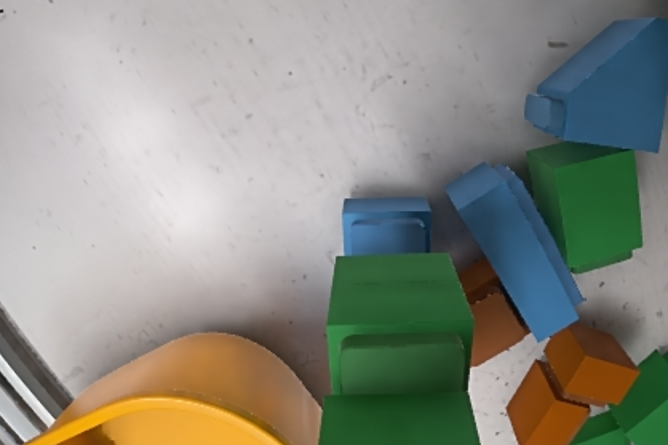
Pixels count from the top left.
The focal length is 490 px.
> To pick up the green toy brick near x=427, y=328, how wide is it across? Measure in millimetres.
31 millimetres
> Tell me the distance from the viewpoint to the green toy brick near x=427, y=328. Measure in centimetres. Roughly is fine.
10 centimetres
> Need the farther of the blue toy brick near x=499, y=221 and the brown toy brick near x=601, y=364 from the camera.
The brown toy brick
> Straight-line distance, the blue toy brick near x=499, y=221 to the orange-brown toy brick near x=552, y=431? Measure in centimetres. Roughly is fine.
10 centimetres
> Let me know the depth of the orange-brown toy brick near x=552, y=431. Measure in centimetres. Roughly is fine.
20 centimetres
